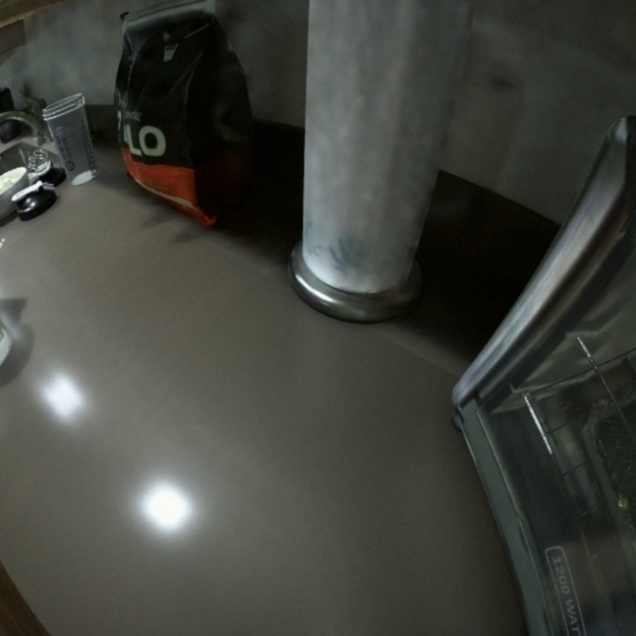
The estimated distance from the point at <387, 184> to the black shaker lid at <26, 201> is 68.2 centimeters.
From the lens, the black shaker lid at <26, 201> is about 46.4 centimeters away.
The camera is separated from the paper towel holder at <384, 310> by 34.4 centimeters.
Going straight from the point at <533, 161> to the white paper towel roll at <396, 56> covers 24.7 centimeters.
